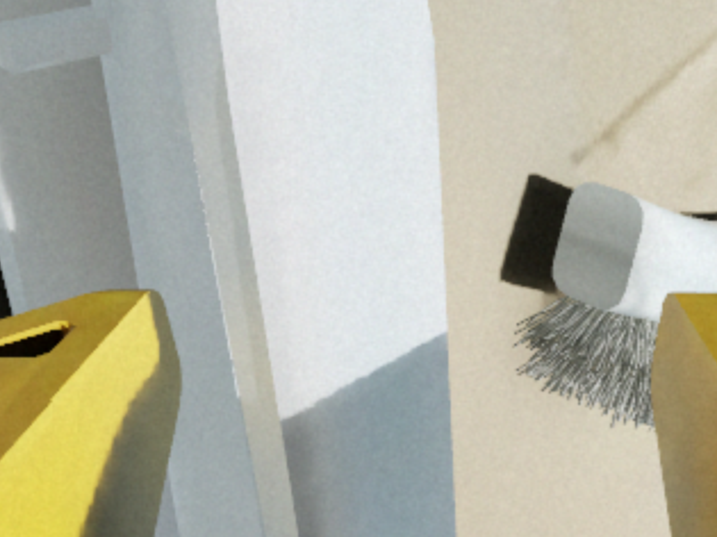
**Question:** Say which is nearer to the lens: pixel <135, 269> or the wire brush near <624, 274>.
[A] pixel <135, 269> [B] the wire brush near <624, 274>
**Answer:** A

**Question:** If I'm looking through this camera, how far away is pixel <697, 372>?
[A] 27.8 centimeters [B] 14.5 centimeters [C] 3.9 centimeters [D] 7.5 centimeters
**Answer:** D

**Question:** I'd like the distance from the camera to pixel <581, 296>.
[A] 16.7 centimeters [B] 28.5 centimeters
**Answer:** A

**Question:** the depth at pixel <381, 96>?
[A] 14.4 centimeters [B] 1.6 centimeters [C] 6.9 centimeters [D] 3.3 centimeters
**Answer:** C

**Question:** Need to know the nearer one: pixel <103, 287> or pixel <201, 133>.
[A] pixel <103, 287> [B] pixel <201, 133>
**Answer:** B

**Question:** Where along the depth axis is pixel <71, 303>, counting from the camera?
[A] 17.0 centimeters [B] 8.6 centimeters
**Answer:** B

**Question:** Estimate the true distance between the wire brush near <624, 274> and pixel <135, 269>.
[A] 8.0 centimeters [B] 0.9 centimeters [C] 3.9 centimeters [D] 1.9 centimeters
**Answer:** A

